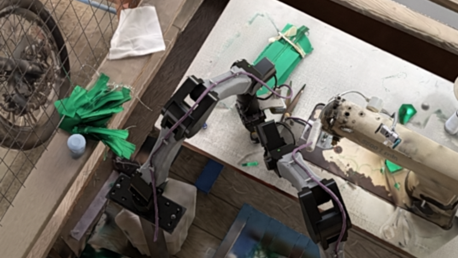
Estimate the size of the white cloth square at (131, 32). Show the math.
Actual size ≈ 14.1 cm
Edge pixels: (112, 36), (160, 27)
Size in the image = √((160 − 112)² + (36 − 27)²) = 49 px
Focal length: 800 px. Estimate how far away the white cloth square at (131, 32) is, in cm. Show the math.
Depth = focal length × actual size / size in the image = 800 × 14.1 / 49 = 230.2 cm
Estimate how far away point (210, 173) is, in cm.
297.2
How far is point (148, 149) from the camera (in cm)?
273.3
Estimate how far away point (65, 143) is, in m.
2.180
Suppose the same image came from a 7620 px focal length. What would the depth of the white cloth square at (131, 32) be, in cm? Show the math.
Depth = focal length × actual size / size in the image = 7620 × 14.1 / 49 = 2192.7 cm
